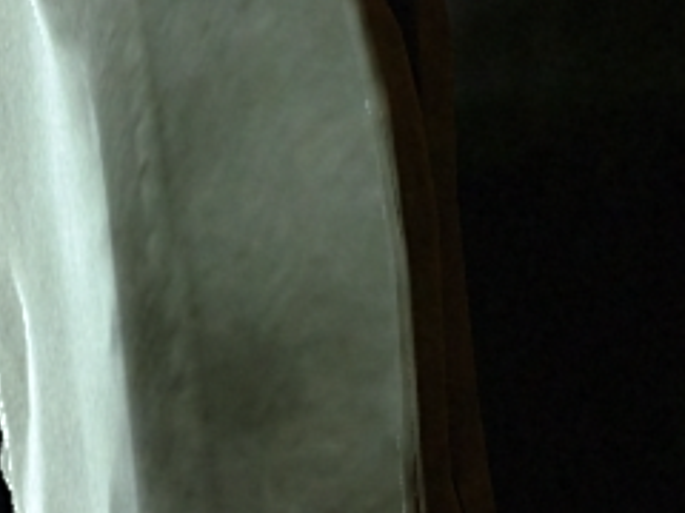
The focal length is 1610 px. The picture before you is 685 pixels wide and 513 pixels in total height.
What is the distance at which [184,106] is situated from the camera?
7.9 centimetres

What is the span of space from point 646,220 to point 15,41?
0.068m

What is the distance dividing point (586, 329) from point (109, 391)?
78 millimetres

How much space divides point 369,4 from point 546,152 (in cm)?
11.9

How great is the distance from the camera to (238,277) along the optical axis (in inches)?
3.06

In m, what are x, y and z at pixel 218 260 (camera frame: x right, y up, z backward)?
(-0.006, 0.000, -0.079)

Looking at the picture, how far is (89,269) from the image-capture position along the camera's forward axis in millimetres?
119

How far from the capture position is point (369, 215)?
70mm

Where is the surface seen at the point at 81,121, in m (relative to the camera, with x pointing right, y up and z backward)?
(-0.017, 0.009, -0.104)

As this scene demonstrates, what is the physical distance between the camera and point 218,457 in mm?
80

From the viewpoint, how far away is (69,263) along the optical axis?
13.8 cm

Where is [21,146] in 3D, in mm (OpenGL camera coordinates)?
(-34, 12, -171)

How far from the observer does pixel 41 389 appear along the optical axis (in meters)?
0.173

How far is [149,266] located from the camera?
84mm

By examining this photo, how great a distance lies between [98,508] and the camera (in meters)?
0.139
